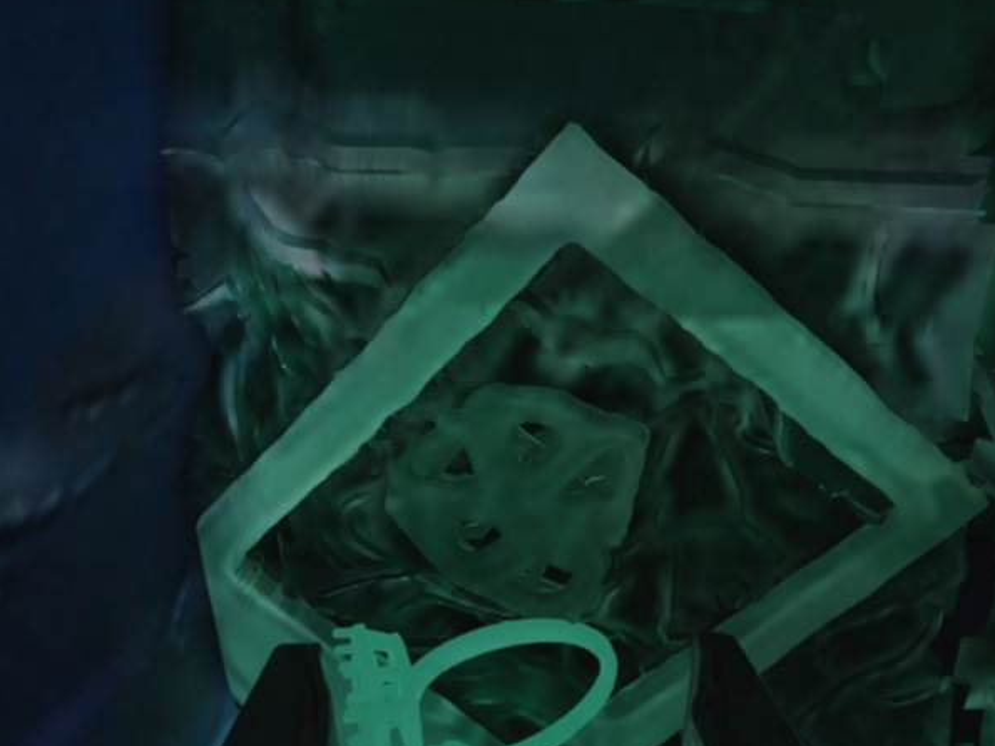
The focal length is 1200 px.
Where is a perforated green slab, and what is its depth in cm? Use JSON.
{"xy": [500, 444], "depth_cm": 10.2}
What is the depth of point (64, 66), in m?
0.09
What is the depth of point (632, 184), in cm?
9.2
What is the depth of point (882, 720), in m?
0.12
